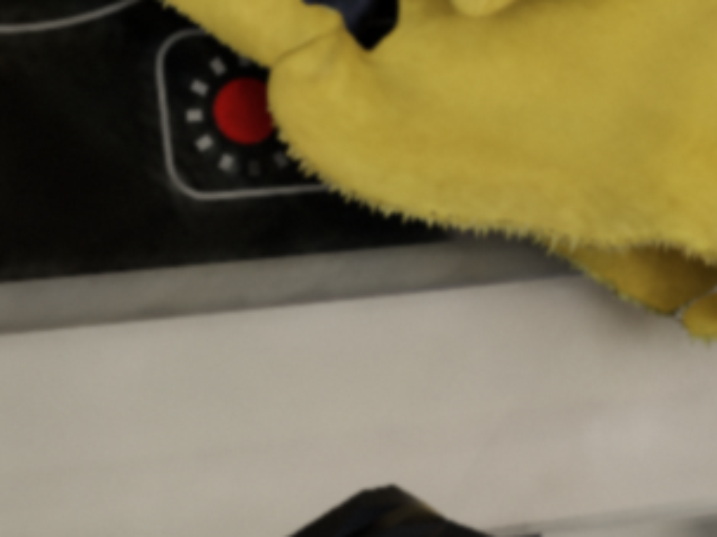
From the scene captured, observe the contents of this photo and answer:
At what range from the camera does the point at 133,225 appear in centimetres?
28.7

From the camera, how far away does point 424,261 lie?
0.987ft

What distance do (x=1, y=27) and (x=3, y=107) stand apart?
0.55 inches

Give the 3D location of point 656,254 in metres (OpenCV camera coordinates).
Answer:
(0.054, -0.003, 0.305)

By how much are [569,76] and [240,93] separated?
57 millimetres

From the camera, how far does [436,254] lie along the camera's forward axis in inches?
11.88

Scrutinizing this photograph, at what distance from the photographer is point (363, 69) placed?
0.946ft

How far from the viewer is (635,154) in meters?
0.287

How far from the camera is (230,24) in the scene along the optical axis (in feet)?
0.931

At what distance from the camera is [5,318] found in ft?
0.914

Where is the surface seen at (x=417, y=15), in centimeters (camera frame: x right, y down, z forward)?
(1.0, -4.3, 28.7)

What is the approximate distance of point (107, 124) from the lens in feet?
0.941

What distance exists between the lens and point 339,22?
0.941ft

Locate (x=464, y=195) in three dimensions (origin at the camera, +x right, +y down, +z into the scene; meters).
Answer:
(0.018, -0.012, 0.281)
